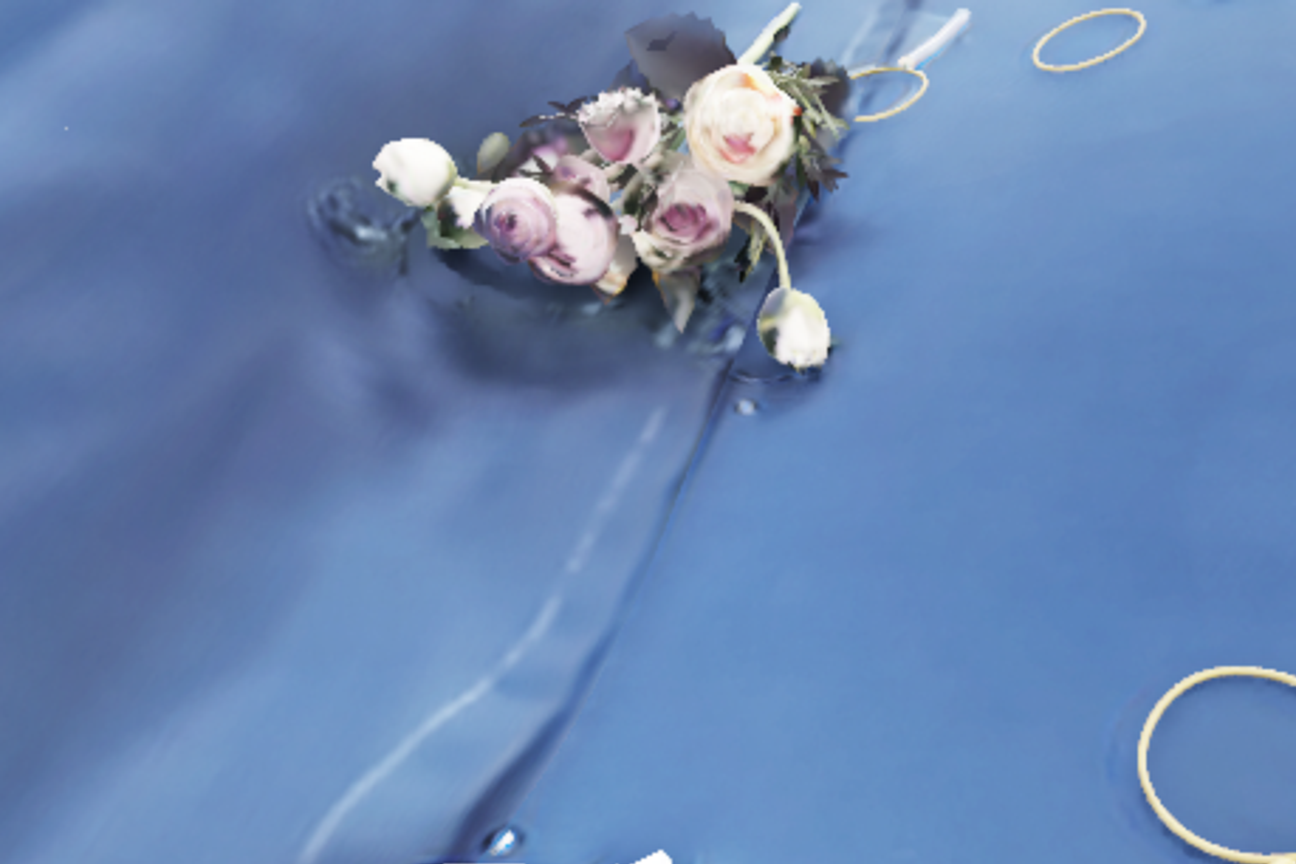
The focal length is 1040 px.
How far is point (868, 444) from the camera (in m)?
0.31
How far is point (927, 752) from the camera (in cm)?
23.2
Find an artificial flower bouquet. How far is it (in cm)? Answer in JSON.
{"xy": [571, 170], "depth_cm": 38.7}
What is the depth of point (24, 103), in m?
0.31
